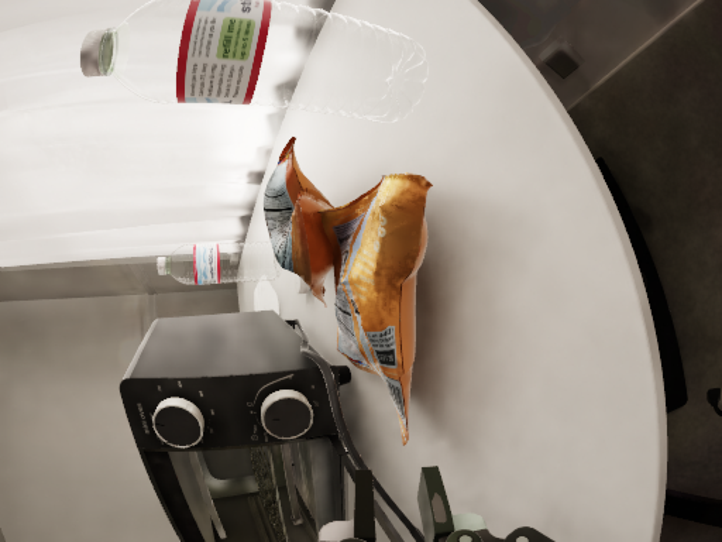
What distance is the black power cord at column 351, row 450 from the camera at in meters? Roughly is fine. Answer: The camera is 0.16 metres from the black power cord at column 351, row 450.
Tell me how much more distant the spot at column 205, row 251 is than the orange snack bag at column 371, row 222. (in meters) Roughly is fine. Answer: Estimated 0.26 metres.
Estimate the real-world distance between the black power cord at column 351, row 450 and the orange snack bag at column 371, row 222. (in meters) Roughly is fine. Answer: Estimated: 0.13 metres.
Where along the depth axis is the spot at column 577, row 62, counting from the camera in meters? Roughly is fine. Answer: Maybe 0.48 metres.
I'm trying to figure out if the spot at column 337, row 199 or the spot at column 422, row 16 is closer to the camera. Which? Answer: The spot at column 422, row 16, it seems.
